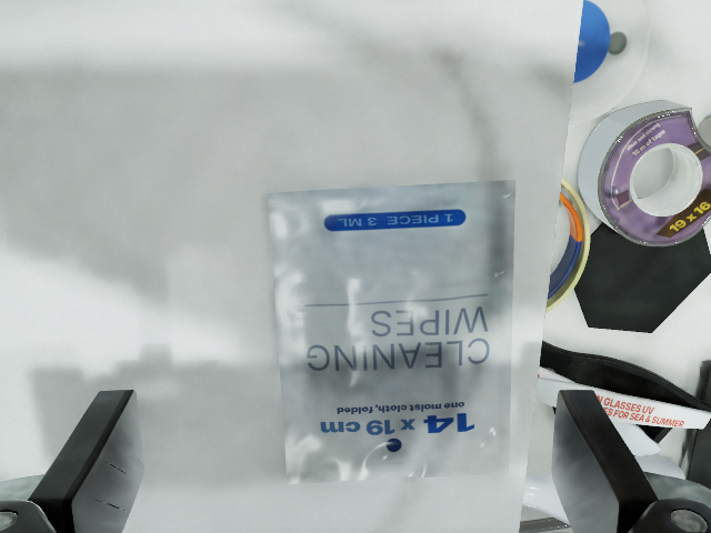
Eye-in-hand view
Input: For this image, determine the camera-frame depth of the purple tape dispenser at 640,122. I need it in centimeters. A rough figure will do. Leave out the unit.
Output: 28
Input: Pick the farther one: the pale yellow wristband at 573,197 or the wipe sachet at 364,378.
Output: pale yellow wristband
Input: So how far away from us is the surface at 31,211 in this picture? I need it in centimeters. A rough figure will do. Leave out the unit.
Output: 17
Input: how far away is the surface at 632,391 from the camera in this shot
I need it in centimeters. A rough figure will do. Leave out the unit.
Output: 35
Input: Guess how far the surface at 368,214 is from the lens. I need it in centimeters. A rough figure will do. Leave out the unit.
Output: 17
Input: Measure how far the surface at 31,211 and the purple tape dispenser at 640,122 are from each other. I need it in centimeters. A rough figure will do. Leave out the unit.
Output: 22
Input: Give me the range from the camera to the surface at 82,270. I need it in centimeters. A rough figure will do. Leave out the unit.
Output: 17
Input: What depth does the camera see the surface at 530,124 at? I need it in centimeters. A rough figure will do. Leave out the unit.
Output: 16
